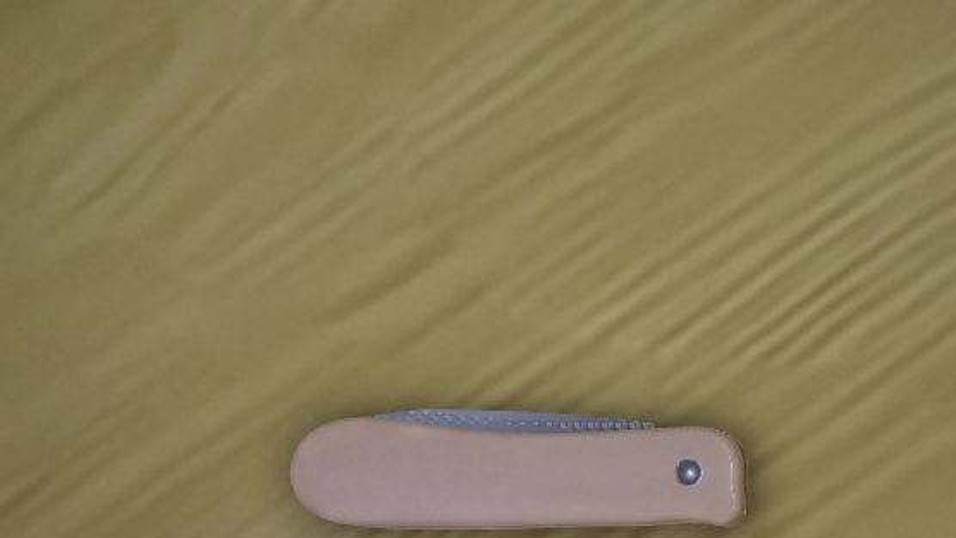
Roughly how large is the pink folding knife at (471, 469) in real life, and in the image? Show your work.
Actual size ~ 10.1 cm
Edge pixels: (291, 469), (749, 469)
Size in the image = 749 - 291 = 458 px
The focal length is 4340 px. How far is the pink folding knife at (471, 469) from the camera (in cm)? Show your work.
Distance = focal length * actual size / size in the image = 4340 * 10.1 / 458 = 95.7 cm
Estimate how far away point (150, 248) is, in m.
0.96
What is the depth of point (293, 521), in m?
0.95
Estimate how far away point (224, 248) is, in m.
0.95
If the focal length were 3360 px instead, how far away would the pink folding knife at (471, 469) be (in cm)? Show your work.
Distance = focal length * actual size / size in the image = 3360 * 10.1 / 458 = 74.1 cm
